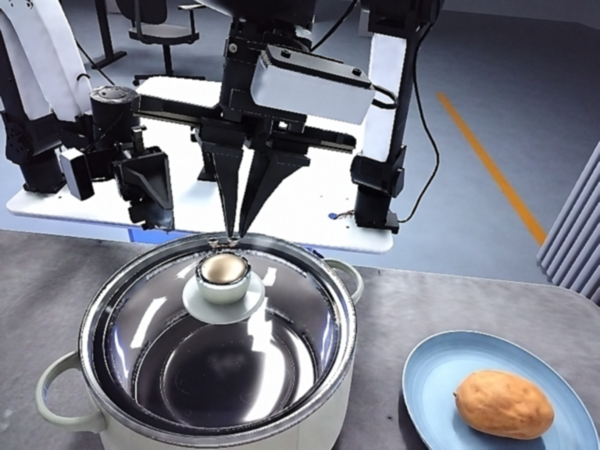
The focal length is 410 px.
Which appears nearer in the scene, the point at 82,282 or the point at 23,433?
the point at 23,433

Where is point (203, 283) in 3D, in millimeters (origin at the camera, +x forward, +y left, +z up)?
(317, 75, -46)

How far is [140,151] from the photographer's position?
0.518 meters

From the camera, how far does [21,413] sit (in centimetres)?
41.3

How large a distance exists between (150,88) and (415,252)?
1.340 meters

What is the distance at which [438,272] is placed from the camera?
1.819 m

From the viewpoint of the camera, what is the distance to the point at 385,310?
22.38 inches

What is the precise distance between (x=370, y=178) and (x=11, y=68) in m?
0.551

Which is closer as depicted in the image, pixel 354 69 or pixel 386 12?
pixel 354 69

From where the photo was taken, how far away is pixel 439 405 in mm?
451

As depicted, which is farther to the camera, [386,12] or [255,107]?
[386,12]

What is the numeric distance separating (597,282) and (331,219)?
4.359 ft

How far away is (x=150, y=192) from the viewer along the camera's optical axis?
505mm

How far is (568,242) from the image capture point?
66.66 inches

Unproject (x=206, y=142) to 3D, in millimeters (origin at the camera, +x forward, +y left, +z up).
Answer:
(271, 62, 55)

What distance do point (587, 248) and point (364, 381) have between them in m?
1.515

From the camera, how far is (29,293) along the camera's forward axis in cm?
54.5
